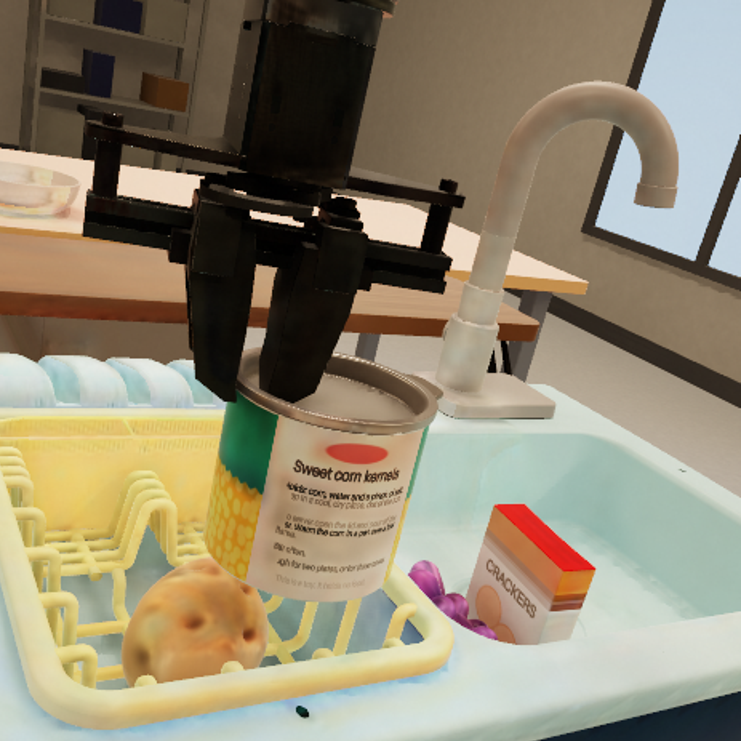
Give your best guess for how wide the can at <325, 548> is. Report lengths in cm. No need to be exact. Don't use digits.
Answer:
Six centimetres
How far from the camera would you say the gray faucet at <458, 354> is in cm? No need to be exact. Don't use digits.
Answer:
Forty-nine centimetres
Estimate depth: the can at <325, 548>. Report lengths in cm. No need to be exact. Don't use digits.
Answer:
Twenty-four centimetres
